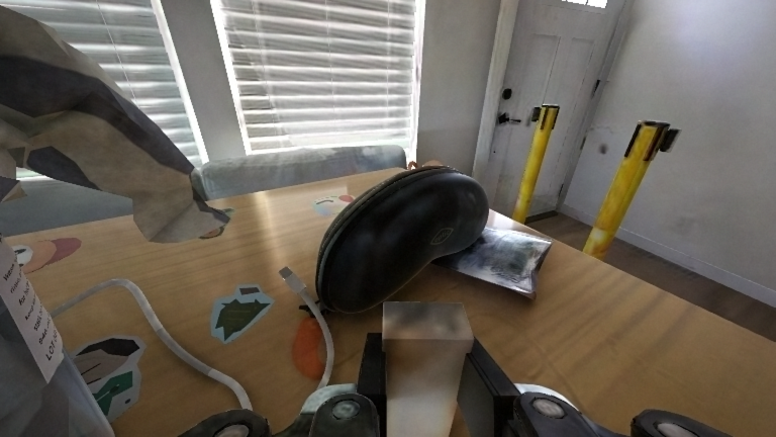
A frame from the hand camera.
how to center the jaws on the white cable @ (95, 289)? left or right, up or down, how much
Answer:
For a straight-on approach to the white cable @ (95, 289), shift the end effector 18.3 cm left and 1.1 cm up.
With respect to the gripper, is the black case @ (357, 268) located on the left or on the right?
Answer:
The black case lies to the gripper's left.
fingertips to the white cable @ (95, 289), forward component along the tool axis only?
Answer:
The white cable @ (95, 289) lies ahead of the gripper tips, along the gripper axis, by 6.3 cm.
how far ahead of the gripper tips is the black case along its axis
Answer:
The remaining forward travel before the fingers are even with the black case is 6.1 cm.
